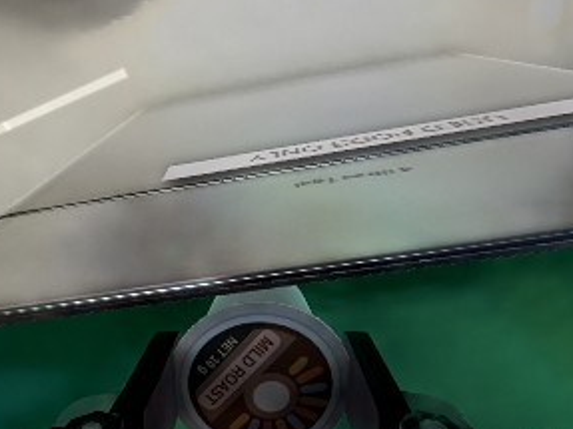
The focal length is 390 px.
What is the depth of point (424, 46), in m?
0.231
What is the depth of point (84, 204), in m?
0.105
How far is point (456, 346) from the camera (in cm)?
19.2
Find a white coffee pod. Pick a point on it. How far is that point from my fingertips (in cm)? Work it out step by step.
Where the fingertips would meet: at (260, 357), depth: about 12.0 cm
White coffee pod: at (240, 392), depth: about 10.8 cm
Forward = object depth - fingertip depth = 10.8 - 12.0 = -1.2 cm
Right of the fingertips: about -0.5 cm
Down from the fingertips: about 0.7 cm
Straight-line distance = sqrt(forward^2 + right^2 + down^2) = sqrt((-1.2)^2 + (-0.5)^2 + 0.7^2) = 1.5 cm
